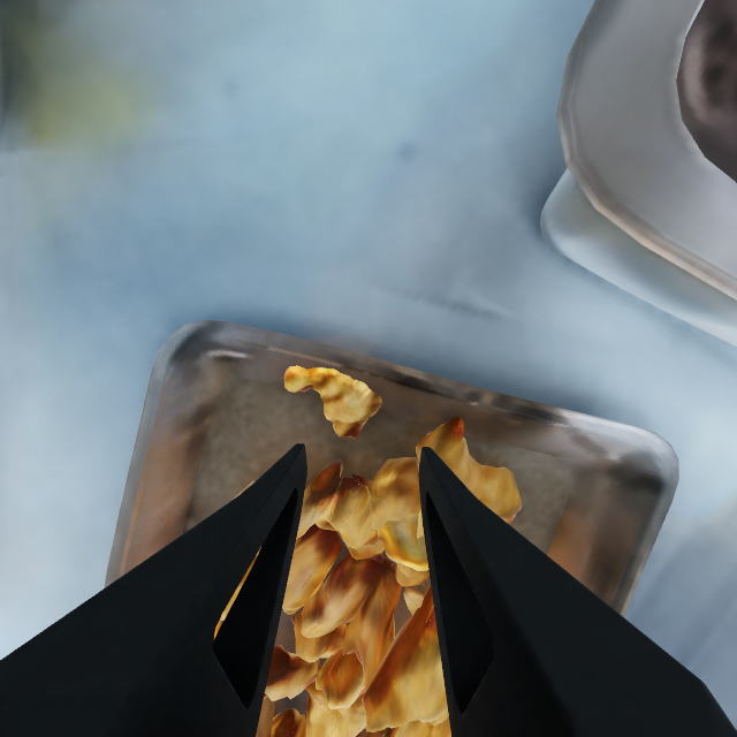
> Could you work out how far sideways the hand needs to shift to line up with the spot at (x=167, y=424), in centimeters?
For the spot at (x=167, y=424): 9.3 cm to the left.
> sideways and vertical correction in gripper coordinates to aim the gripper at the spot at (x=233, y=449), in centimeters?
The in-plane displacement from the gripper axis to the spot at (x=233, y=449) amounts to 7.1 cm to the left and 3.3 cm down.
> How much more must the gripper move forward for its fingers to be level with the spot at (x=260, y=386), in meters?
Around 0.050 m to go.
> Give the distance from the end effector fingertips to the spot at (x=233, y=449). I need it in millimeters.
87 mm, roughly.
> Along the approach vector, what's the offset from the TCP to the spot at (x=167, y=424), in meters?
The spot at (x=167, y=424): 0.028 m.
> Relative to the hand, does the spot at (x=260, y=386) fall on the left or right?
Left, judging by the image.
